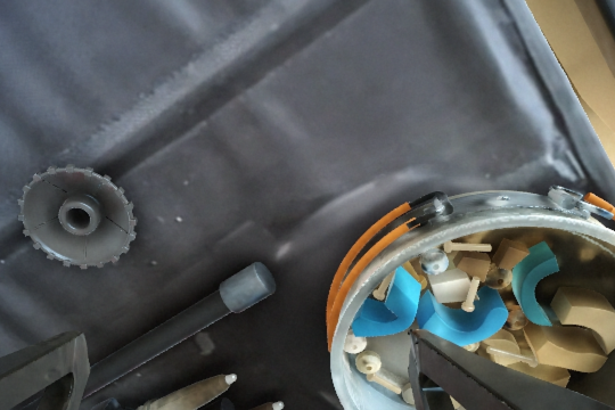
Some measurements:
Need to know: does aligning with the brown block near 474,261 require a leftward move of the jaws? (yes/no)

no

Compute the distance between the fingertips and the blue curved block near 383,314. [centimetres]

That's about 13.6 cm.

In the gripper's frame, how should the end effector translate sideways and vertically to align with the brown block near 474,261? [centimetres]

You'd move 10.2 cm right and 2.5 cm down.

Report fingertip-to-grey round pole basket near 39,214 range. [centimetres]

About 15.2 cm from the grey round pole basket.

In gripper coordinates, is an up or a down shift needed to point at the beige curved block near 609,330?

It's down.

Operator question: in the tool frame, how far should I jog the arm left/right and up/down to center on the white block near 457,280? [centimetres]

The gripper should go 9.5 cm right and 3.5 cm down.

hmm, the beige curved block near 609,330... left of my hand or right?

Easy: right.

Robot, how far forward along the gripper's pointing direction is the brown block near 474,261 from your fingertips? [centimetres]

11.0 cm or so.

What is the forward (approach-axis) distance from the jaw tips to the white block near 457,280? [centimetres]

Roughly 11.0 cm ahead of the tips.

